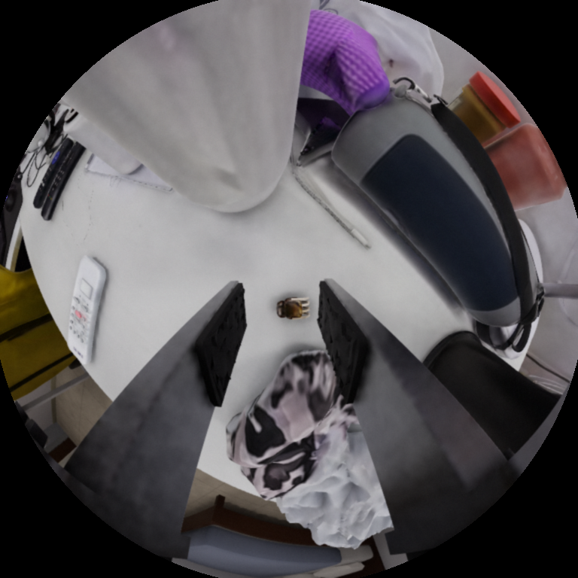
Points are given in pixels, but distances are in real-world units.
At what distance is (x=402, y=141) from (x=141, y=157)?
13.7 centimetres

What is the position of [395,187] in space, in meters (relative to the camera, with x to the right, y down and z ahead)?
(0.071, -0.068, 0.112)

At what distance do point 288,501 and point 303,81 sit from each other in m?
0.38

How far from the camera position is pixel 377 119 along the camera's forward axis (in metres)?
0.09

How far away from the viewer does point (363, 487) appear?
122mm

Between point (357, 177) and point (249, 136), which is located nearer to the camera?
point (249, 136)

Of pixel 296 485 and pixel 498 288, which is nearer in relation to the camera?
pixel 498 288

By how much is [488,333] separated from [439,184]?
0.726 feet

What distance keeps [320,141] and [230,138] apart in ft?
0.40

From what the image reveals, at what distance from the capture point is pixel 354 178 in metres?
0.14

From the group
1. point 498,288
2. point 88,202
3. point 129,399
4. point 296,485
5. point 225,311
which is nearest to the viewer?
point 129,399

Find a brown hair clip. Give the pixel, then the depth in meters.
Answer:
[294, 307], 0.163 meters

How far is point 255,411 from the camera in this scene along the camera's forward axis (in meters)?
0.13

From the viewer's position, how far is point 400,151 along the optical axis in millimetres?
91

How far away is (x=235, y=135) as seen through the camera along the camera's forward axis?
0.06 metres

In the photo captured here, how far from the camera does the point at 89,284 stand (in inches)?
5.97

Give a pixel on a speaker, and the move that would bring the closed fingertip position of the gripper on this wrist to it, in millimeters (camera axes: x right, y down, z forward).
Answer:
(403,176), offset (75, -77, 6)

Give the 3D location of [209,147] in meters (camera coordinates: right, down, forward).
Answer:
(-0.031, -0.055, 0.063)

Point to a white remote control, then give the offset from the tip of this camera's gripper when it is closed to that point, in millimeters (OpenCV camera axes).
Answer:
(90, 281), offset (-217, -15, 57)

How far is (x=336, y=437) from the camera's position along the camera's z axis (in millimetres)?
155
